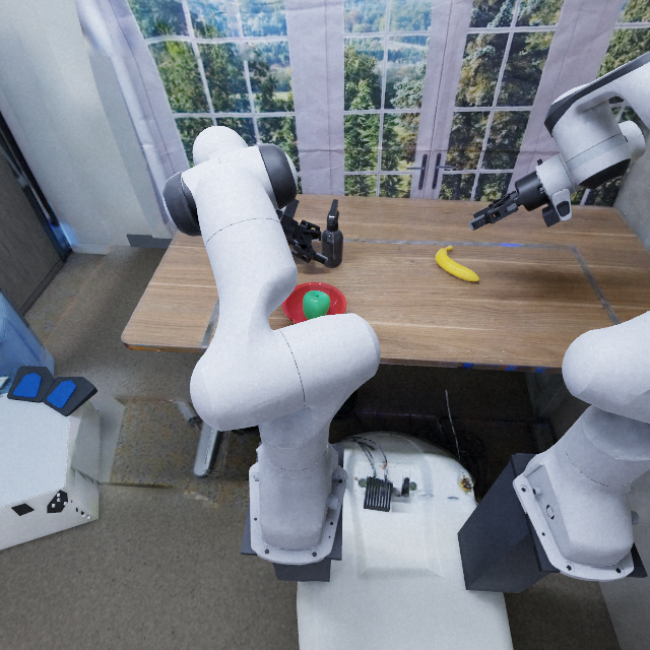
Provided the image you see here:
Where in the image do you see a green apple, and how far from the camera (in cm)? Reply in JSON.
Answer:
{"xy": [316, 299], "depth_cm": 103.0}

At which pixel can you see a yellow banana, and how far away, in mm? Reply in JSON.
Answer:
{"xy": [449, 262], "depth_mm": 1208}

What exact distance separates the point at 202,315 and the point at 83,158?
1792 millimetres

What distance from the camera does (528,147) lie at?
1.37 metres

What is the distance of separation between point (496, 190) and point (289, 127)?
0.74 m

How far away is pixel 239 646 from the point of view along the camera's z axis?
1.32 m

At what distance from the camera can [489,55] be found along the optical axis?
118.9 cm

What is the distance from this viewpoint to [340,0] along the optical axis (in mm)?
1100

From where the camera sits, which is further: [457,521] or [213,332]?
[457,521]

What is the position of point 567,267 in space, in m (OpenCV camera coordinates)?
(0.716, -0.170, 1.250)

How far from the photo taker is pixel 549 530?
0.73 meters

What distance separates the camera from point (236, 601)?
1397 millimetres

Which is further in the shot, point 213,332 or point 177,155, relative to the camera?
point 177,155

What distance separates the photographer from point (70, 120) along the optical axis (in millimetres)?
2157

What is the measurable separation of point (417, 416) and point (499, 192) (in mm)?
978

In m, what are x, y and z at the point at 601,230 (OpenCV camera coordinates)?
(0.906, -0.311, 1.385)

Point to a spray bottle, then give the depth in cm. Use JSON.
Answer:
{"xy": [333, 244], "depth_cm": 116.6}

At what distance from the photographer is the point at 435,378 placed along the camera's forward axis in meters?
2.02

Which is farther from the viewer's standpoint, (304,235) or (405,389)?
(405,389)

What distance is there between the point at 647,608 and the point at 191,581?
1402 mm
